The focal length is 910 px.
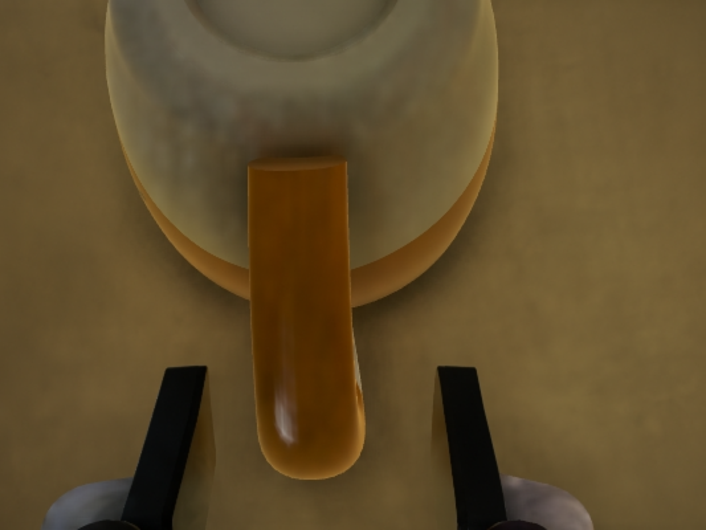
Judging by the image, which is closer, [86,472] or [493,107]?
[493,107]

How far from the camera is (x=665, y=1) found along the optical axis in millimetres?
244

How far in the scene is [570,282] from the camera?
0.23 m

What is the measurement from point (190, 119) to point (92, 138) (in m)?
0.10

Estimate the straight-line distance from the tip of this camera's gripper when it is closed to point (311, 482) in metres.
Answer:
0.06

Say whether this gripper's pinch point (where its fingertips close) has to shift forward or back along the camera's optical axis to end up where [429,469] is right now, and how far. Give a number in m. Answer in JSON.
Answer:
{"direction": "forward", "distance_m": 0.056}

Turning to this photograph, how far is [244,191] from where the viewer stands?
156 millimetres

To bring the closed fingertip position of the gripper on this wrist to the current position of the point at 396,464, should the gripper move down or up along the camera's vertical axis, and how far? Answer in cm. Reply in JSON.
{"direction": "down", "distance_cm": 2.3}

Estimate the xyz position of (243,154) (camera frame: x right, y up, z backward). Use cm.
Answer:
(-1.8, 1.8, -14.6)

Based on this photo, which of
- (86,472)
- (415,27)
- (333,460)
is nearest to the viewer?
(415,27)

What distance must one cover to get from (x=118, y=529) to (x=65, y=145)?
140 millimetres

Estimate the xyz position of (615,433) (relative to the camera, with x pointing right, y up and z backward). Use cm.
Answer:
(6.3, -4.1, -21.9)

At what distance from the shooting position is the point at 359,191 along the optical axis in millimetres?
157

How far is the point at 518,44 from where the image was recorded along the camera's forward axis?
0.790ft

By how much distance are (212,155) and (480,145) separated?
0.06 m

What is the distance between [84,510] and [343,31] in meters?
0.08

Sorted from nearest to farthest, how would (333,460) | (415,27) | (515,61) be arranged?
(415,27), (333,460), (515,61)

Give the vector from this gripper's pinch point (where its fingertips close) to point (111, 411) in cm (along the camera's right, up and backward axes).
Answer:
(-5.3, -1.0, -5.8)

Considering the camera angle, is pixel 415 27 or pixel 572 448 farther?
pixel 572 448

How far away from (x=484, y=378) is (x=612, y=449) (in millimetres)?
35

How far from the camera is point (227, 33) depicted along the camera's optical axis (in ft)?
0.47

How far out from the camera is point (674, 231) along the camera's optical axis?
0.23m

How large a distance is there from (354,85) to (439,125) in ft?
0.07

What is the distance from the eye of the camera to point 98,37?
0.785 feet

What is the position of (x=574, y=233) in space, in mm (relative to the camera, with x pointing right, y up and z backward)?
(56, 8, -230)

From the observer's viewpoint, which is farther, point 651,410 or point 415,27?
point 651,410

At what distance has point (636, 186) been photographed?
233mm
